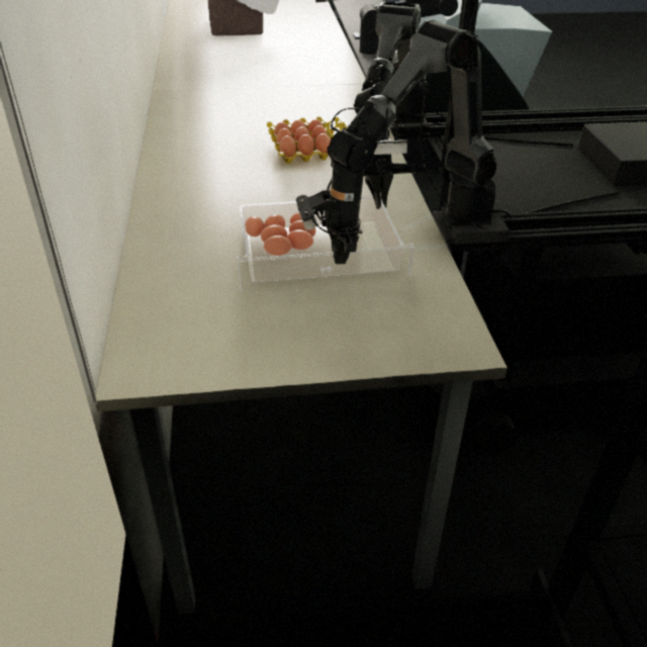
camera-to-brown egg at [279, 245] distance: 4.6 ft.
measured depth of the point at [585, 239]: 5.0 ft.
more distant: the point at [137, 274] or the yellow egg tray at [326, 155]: The yellow egg tray at [326, 155].
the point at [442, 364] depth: 3.9 ft.
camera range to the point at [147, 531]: 5.0 ft.
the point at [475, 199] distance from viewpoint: 4.7 ft.
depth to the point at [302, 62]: 7.9 ft.
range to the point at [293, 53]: 8.2 ft.
